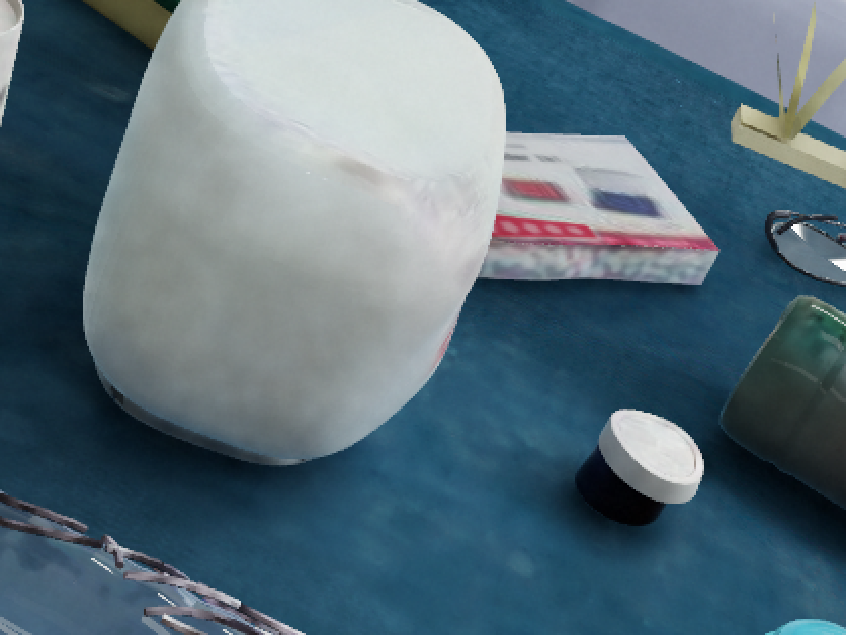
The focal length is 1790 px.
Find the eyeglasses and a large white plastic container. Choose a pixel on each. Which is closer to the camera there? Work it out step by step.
Eyeglasses: at (788, 237), depth ≈ 87.8 cm
Large white plastic container: at (235, 221), depth ≈ 50.4 cm
Compare the depths: 50.4 < 87.8
Answer: large white plastic container
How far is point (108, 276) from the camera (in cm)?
53.0
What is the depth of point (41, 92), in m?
0.73
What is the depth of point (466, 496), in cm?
60.5
